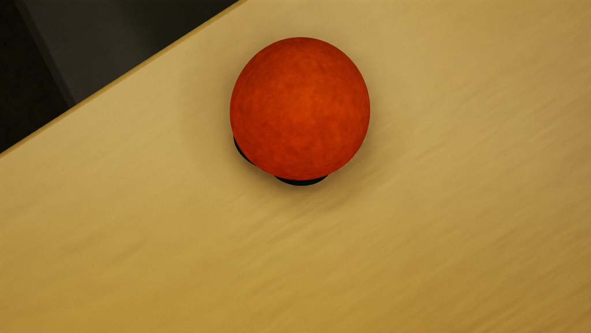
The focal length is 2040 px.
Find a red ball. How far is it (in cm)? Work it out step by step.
Pixel: (310, 125)
Opposite edges: (264, 171), (336, 47)
Apparent span = √((336 − 264)² + (171 − 47)²) = 143 px
Real span ≈ 4.8 cm
Distance from the camera = focal length × real span ÷ apparent span = 2040 × 4.8 ÷ 143 = 68.5 cm
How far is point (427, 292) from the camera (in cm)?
68.9
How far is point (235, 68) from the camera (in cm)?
71.1
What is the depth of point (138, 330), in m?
0.68
